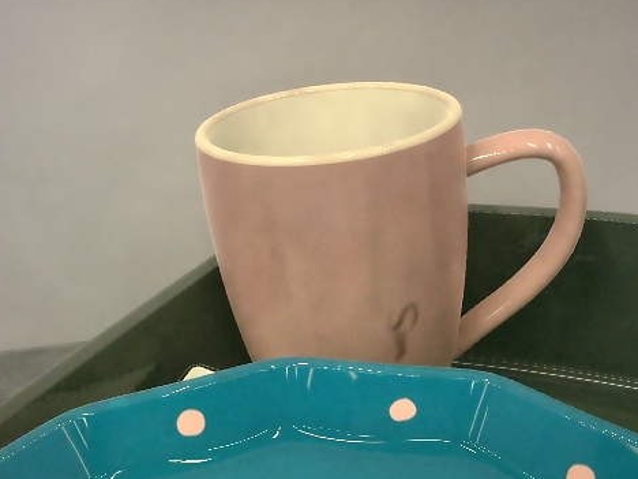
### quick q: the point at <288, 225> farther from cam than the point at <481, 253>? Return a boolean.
False

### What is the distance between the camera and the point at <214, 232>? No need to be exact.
The distance between the lens and the point at <214, 232> is 26 cm.

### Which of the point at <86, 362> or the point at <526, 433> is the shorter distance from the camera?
The nearer to the camera, of the point at <86, 362> and the point at <526, 433>, is the point at <526, 433>.

